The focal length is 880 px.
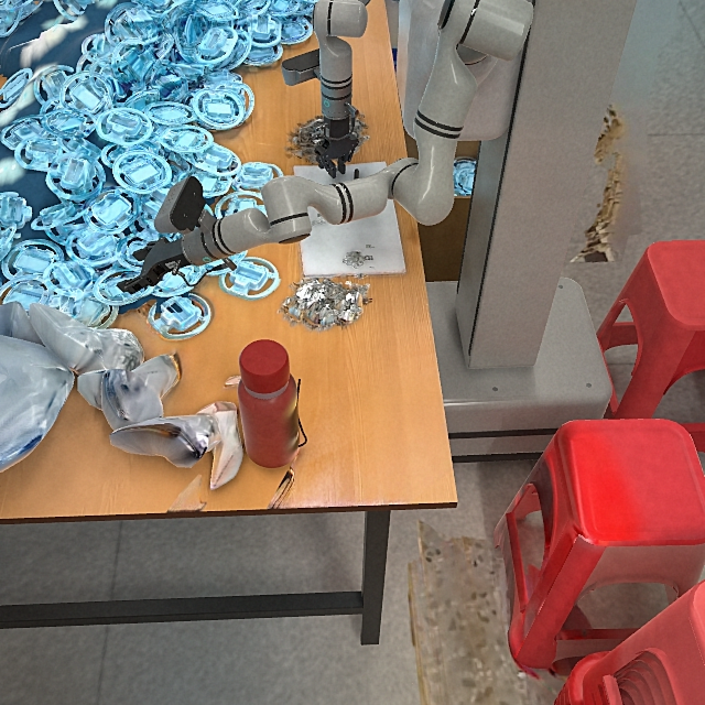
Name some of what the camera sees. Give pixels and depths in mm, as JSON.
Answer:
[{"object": "pale blue wheel-shaped component", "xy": [252, 279], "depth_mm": 1579}, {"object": "red thermos bottle", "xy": [264, 437], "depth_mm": 1268}]

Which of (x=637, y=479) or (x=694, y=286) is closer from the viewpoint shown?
(x=637, y=479)

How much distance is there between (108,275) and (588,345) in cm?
112.4

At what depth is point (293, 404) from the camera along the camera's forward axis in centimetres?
124.5

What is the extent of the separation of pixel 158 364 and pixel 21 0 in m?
1.074

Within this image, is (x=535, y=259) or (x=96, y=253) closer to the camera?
(x=96, y=253)

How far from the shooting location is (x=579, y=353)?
2065 mm

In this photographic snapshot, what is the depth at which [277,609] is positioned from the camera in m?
1.750

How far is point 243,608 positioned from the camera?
1750mm

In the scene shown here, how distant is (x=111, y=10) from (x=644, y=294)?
4.266 ft

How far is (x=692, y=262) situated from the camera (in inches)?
78.08

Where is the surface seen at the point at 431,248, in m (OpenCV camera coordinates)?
(0.208, -0.275, 2.326)

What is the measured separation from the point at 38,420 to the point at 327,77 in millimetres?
767

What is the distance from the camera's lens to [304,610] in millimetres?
1754

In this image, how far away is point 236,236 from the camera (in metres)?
1.269

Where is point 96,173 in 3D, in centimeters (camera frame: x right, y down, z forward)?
(-48.4, -33.8, 166.7)

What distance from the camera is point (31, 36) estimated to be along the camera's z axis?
2.002 meters

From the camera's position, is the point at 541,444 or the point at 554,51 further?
the point at 541,444
